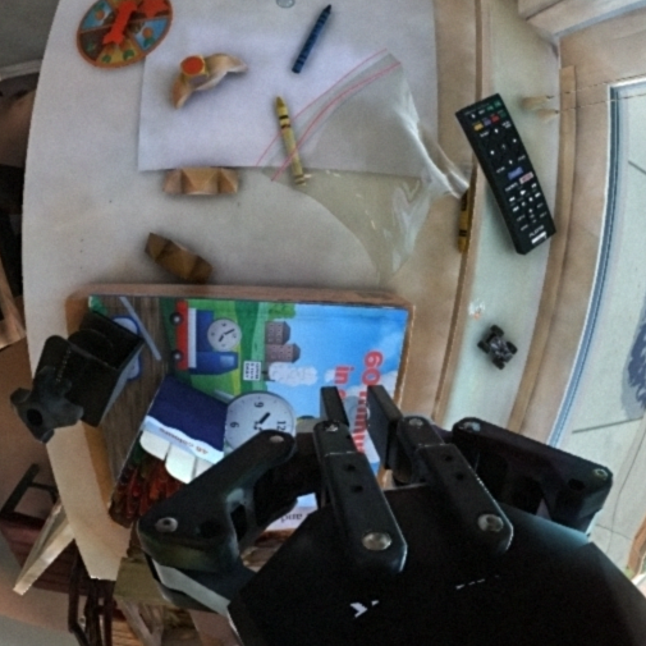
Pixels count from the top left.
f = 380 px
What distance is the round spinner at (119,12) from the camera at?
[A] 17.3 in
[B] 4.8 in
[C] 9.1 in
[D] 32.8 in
C
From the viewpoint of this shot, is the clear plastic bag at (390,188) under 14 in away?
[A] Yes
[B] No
A
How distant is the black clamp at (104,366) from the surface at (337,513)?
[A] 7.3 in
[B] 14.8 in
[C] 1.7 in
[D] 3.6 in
A
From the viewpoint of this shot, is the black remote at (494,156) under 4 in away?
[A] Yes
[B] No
B
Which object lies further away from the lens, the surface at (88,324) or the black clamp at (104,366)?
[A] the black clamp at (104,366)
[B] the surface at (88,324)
B
